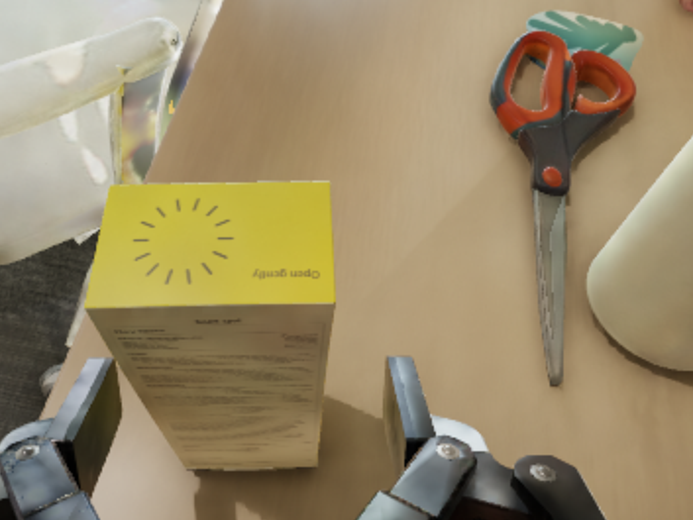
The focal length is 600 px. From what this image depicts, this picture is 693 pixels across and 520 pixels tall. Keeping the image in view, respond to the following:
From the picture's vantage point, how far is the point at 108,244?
122mm

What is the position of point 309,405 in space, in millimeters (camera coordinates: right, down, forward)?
(-11, 41, 167)

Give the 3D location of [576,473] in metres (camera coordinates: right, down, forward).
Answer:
(0.047, 0.044, 0.128)

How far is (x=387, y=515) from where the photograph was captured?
11.0 centimetres

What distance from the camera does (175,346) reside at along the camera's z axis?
0.13m

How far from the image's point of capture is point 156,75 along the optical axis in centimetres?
51.7

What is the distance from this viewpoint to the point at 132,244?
0.12m

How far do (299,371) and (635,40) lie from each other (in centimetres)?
34.0

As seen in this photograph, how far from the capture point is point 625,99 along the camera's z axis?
1.086ft

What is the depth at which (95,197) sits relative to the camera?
2.221 ft

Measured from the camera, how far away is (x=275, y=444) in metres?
0.20

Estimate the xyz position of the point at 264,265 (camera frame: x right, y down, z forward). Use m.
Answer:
(-0.017, 0.001, 0.122)

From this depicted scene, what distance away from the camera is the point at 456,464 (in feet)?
0.42

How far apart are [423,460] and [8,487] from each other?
0.280 ft
